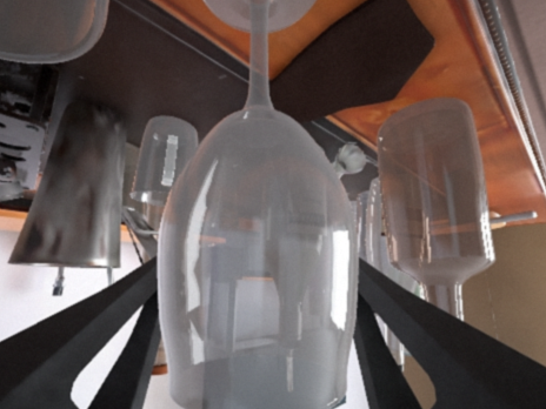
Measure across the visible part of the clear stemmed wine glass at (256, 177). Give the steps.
True span: about 5.6 cm
Opposite edges: (176, 177), (338, 177)
Span in the image = 338 - 176 = 162 px
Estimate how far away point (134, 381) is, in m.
0.089
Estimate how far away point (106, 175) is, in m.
0.278
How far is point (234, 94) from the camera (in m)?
0.265
